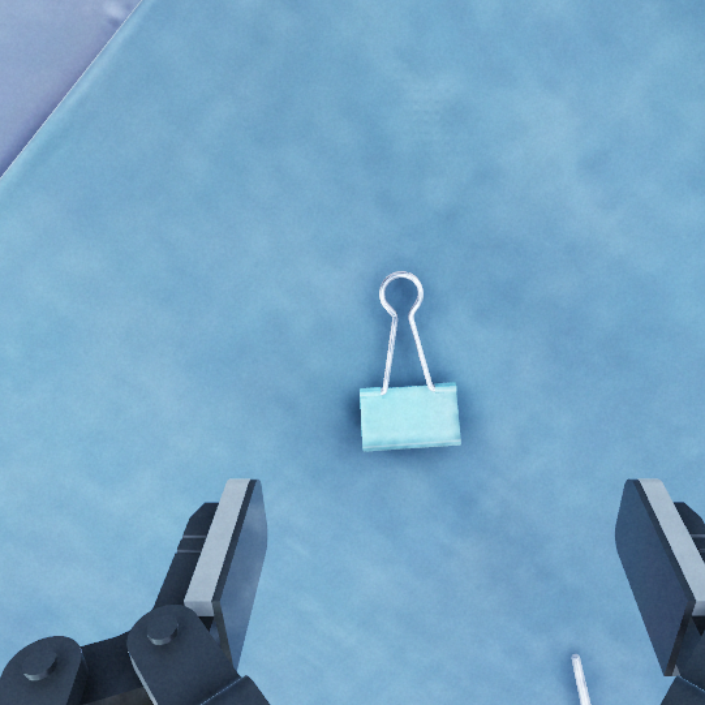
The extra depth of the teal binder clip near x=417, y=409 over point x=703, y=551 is 7.5 cm.
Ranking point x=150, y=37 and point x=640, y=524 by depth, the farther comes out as point x=150, y=37.
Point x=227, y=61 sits 18.6 cm from the camera.
